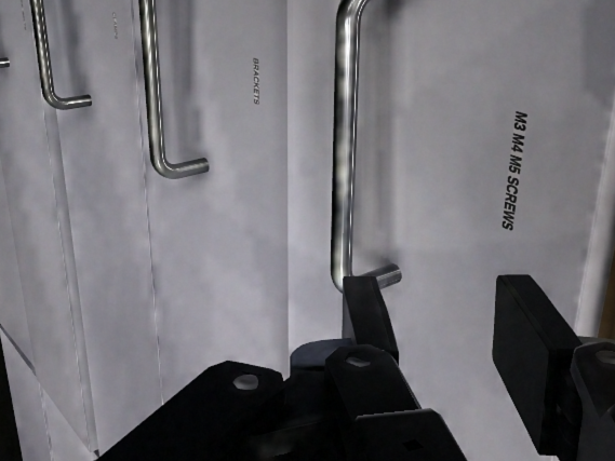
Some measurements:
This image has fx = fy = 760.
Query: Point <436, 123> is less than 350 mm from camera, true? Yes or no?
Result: Yes
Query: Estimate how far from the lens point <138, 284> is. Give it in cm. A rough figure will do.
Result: ~49 cm
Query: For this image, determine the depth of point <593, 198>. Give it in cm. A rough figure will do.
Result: ~20 cm
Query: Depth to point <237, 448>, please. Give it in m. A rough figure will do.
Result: ~0.11 m
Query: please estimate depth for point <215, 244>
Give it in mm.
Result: ~386 mm
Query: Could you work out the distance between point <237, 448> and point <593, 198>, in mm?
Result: ~128 mm
